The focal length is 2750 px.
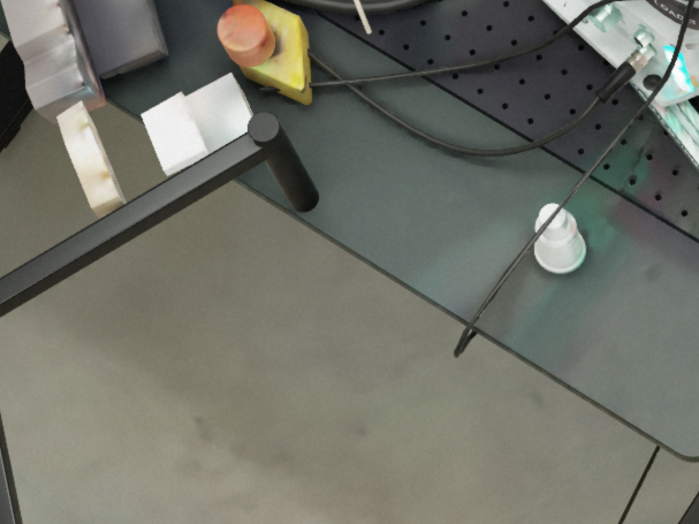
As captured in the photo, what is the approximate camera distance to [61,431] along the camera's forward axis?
317.9 cm

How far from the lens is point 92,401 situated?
125.34 inches

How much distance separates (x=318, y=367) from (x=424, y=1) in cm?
90.1

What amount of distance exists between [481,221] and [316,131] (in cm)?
16.5

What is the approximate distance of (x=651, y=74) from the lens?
2227mm

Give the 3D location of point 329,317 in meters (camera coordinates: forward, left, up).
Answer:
(3.167, 0.023, -0.064)

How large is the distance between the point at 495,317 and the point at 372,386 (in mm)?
903

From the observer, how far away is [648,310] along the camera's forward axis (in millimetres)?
2220

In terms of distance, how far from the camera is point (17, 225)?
3267mm

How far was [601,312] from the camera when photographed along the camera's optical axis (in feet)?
7.30

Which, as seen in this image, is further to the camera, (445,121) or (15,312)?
(15,312)

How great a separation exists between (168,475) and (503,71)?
3.275ft

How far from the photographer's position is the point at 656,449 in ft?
7.91

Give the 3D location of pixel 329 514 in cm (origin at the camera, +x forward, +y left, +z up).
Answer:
(309.5, 2.2, -28.4)

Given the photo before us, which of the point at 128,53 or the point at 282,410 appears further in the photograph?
the point at 282,410

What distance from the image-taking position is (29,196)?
3.28 metres
